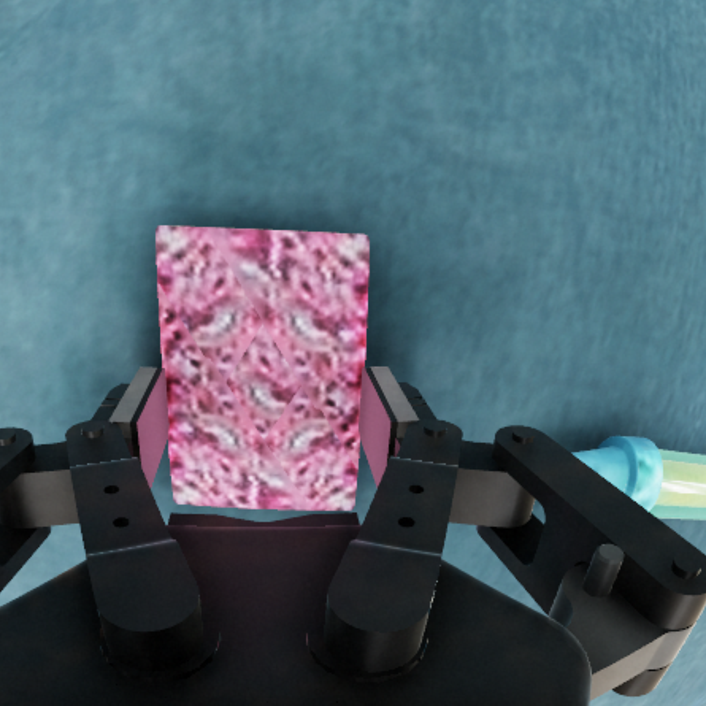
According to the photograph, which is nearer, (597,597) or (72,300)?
(597,597)

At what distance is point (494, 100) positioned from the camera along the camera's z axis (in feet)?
0.492

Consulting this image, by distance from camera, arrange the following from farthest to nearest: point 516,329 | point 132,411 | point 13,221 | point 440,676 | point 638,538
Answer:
point 516,329
point 13,221
point 132,411
point 638,538
point 440,676

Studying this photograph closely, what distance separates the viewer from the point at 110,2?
4.87 inches

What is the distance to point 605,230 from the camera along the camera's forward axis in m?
0.168

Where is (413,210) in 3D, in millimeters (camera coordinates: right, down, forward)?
(18, -41, 156)

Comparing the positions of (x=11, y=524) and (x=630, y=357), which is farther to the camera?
(x=630, y=357)

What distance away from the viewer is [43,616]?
0.057 m

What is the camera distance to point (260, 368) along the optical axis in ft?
0.492

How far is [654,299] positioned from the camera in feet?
0.585

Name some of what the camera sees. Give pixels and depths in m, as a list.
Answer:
- pink patterned card (297,443): 0.160 m

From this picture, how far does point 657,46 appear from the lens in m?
0.152

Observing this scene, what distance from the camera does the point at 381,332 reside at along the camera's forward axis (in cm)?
16.6

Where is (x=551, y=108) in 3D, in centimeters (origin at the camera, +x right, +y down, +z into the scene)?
(6.6, -7.4, 15.3)

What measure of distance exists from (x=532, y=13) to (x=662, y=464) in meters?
0.155

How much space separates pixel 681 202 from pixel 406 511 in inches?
6.37

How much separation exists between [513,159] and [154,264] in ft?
0.373

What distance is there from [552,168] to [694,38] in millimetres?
87
